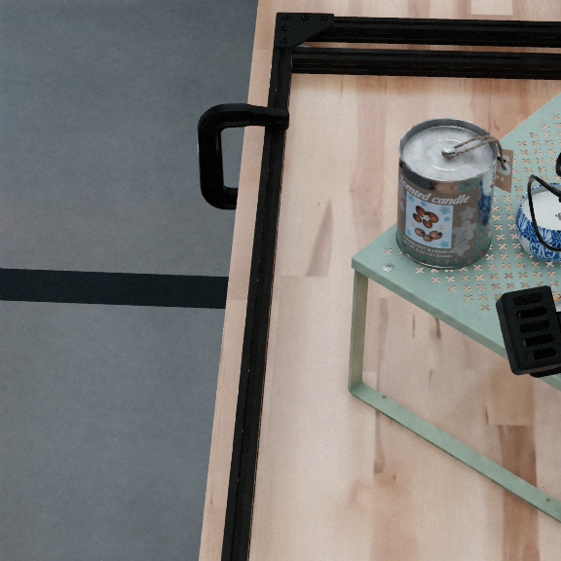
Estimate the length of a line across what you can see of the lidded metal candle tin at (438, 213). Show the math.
Physical size ≈ 7.3 cm
Edges: (397, 212), (491, 216)
Apparent size = √((491 - 397)² + (216 - 212)²) = 94 px
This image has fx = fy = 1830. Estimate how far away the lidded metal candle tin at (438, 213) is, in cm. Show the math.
Depth = focal length · physical size / apparent size = 1830 · 7.3 / 94 = 142.1 cm
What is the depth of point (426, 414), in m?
1.518
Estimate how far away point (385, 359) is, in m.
1.562
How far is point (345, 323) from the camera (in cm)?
159.3
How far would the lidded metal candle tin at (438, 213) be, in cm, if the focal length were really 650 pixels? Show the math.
Depth = focal length · physical size / apparent size = 650 · 7.3 / 94 = 50.5 cm
